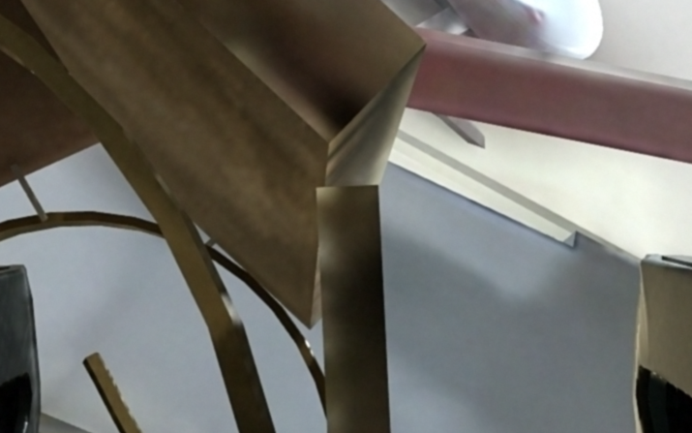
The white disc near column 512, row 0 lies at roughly 944 mm from the camera.
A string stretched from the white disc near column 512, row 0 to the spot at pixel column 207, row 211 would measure 713 mm.
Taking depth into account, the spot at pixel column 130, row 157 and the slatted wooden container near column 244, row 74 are 12 mm apart.
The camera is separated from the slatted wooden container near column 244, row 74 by 111 mm.
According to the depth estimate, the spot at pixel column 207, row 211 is 259 mm from the camera.
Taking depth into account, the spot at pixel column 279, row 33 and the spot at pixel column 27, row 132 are 185 mm apart.
